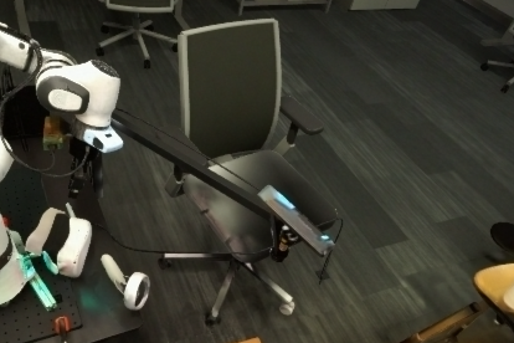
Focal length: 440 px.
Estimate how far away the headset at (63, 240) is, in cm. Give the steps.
Physical span ≈ 15.0 cm
Endpoints: (39, 221), (85, 257)
Span in pixels = sqrt((85 - 39)^2 + (257 - 221)^2) = 58 px
Depth = focal length * physical span / span in pixels = 440 * 15.0 / 58 = 113.8 cm
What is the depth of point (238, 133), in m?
1.837
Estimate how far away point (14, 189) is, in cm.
134.4
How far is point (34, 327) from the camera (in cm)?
105.8
